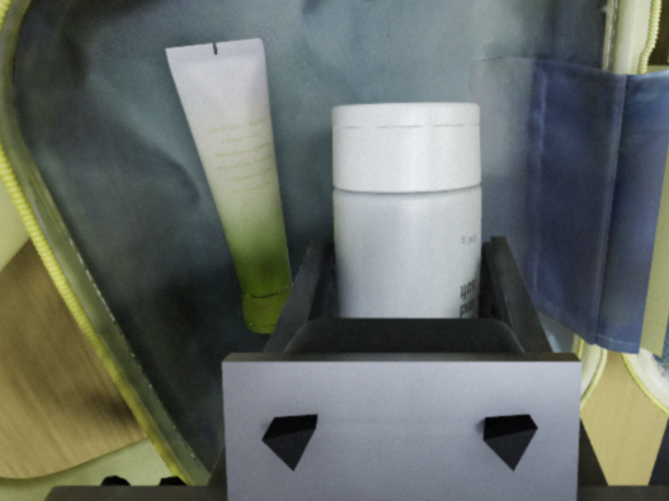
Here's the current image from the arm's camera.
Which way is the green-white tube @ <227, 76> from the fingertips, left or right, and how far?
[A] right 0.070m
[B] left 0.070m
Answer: [B] left 0.070m
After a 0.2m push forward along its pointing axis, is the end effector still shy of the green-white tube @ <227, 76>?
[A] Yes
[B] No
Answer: [B] No
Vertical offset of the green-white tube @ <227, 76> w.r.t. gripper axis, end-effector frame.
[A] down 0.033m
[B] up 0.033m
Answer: [B] up 0.033m
